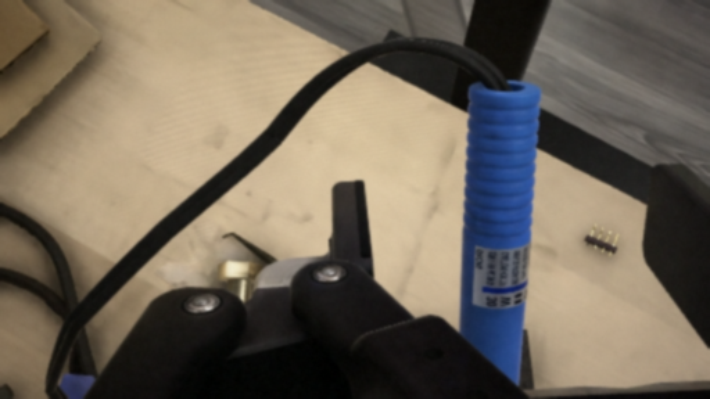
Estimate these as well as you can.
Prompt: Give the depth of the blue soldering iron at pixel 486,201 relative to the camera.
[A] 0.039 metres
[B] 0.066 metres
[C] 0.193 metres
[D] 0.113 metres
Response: [C]

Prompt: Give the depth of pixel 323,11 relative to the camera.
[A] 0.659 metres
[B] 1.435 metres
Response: [B]

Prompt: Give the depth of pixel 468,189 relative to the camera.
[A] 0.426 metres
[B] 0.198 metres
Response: [B]

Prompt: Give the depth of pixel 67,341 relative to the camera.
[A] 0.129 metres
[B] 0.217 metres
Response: [B]

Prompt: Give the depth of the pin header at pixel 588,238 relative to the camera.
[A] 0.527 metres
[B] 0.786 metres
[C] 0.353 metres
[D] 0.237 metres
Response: [C]

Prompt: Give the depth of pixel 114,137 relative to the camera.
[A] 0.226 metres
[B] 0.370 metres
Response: [B]

